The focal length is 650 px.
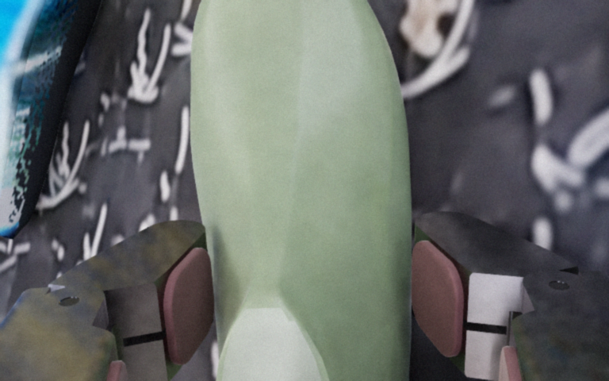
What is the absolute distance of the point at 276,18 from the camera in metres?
0.246

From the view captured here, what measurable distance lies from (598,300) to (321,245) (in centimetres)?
7.4

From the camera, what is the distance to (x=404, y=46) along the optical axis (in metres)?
0.277

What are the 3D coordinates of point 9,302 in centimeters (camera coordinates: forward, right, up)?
(42.8, -19.6, -7.4)

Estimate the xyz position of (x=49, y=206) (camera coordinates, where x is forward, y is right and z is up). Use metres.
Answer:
(0.425, -0.168, -0.011)

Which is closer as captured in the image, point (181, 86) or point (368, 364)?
point (368, 364)

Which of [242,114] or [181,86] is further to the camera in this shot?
[181,86]

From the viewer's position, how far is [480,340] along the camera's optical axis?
18.0 cm

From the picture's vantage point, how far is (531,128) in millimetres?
233

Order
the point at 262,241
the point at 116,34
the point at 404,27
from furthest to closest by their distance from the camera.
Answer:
the point at 116,34
the point at 404,27
the point at 262,241

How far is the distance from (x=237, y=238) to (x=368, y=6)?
4.69 inches

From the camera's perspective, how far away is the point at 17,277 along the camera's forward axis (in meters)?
0.430

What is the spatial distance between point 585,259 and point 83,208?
0.297m

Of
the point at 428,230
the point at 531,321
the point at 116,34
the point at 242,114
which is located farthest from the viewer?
the point at 116,34

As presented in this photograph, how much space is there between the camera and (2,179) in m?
0.386

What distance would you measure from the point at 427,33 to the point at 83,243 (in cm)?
24.1

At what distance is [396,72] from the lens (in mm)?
257

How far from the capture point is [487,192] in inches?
9.37

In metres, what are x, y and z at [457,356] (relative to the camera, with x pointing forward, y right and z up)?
(0.188, 0.044, -0.048)

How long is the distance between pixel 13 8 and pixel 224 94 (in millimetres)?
203

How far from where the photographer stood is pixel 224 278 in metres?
0.200

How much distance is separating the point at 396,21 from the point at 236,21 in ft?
0.245

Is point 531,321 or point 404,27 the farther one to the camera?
point 404,27
